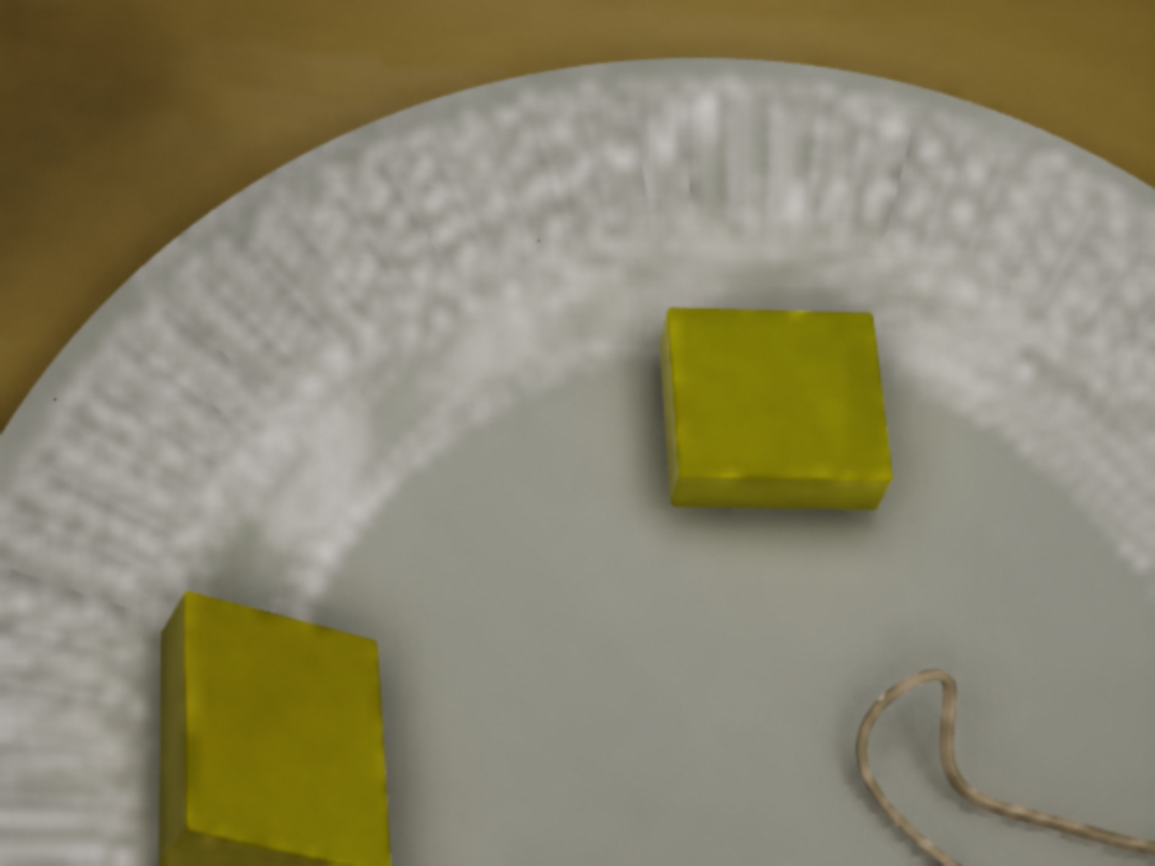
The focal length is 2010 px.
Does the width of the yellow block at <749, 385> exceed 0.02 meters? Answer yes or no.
Yes.
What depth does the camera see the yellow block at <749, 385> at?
About 0.29 meters.
